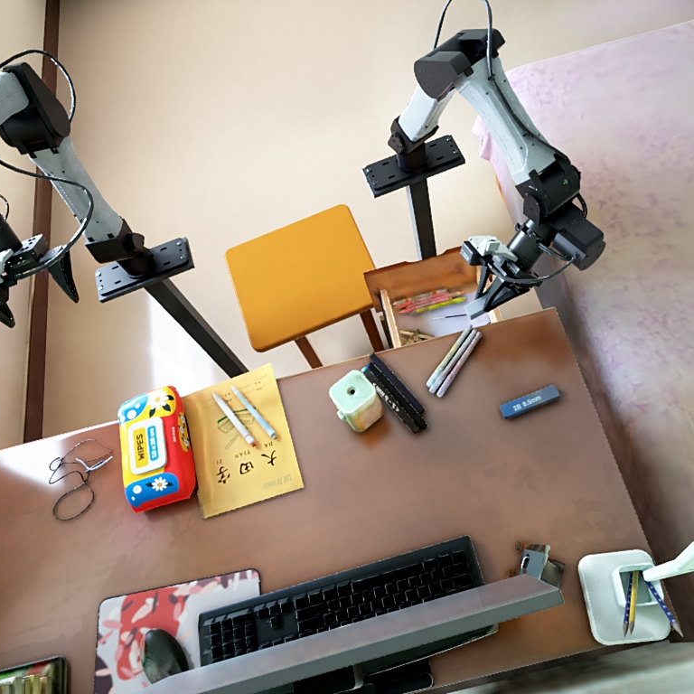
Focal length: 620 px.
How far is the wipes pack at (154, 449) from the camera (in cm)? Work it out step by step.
True span ≈ 21.0 cm
Endpoints: (144, 393), (164, 505)
Span in the image = √((164 - 144)² + (505 - 393)²) = 114 px
Distance from the camera = focal length × true span / span in the image = 620 × 21.0 / 114 = 114.2 cm
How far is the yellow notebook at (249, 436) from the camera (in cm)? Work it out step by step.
True span ≈ 18.4 cm
Endpoints: (192, 452), (288, 427)
Span in the image = √((288 - 192)² + (452 - 427)²) = 99 px
Distance from the camera = focal length × true span / span in the image = 620 × 18.4 / 99 = 115.2 cm
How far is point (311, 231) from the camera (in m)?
1.73
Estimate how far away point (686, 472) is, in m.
1.25
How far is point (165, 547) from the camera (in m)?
1.07
